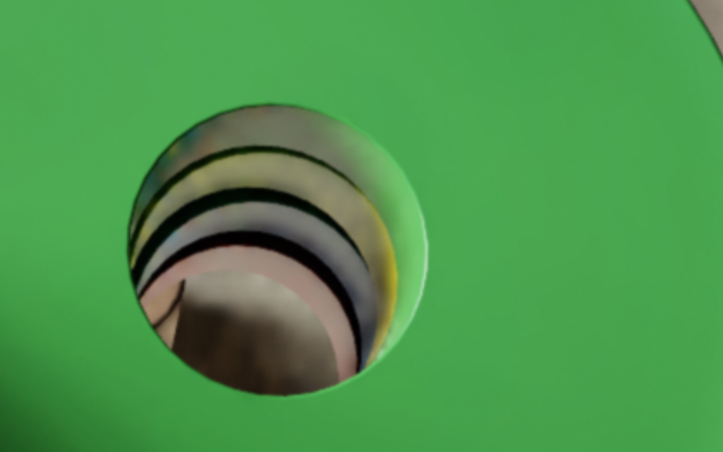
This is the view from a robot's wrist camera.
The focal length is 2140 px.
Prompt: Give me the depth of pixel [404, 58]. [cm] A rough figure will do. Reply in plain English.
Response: Pixel [404, 58] lies at roughly 10 centimeters from the camera.

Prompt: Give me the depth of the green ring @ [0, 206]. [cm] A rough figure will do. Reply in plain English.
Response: The green ring @ [0, 206] lies at roughly 9 centimeters from the camera.

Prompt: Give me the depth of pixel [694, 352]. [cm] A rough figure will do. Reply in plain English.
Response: Pixel [694, 352] lies at roughly 9 centimeters from the camera.

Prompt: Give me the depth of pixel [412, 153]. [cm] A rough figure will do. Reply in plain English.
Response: Pixel [412, 153] lies at roughly 9 centimeters from the camera.

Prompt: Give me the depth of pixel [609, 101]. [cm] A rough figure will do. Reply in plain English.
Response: Pixel [609, 101] lies at roughly 10 centimeters from the camera.

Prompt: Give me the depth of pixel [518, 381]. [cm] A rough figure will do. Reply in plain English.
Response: Pixel [518, 381] lies at roughly 9 centimeters from the camera.

